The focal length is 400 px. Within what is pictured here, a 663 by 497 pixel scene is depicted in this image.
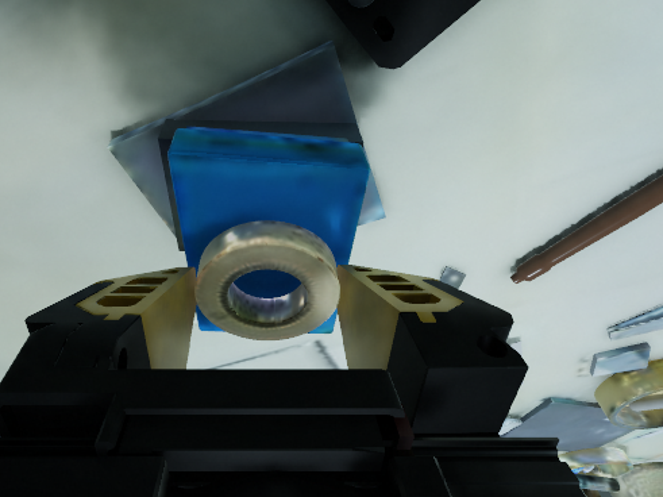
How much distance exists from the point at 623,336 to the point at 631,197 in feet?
0.495

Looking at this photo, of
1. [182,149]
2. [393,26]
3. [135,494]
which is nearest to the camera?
[135,494]

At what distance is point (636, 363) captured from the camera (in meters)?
0.384

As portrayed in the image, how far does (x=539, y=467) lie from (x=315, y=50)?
0.533 feet

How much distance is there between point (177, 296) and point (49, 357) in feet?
0.176

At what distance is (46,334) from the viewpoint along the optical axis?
70 millimetres

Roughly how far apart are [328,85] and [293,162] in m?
0.064

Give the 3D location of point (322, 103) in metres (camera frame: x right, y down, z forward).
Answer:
(-0.006, -0.067, 0.183)

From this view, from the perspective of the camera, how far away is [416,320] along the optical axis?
3.70 inches

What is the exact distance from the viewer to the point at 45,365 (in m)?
0.064

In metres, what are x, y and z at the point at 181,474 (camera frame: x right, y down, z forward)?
(-0.023, 0.035, 0.059)

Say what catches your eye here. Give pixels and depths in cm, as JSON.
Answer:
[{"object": "tape roll", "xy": [305, 311], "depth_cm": 15.3}]

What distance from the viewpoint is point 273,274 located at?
0.166 m

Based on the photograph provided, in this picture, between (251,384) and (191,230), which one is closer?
(251,384)

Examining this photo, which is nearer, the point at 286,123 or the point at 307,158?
the point at 307,158

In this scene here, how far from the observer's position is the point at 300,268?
0.138 metres

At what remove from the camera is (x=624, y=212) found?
252mm

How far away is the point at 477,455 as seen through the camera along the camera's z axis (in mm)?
71
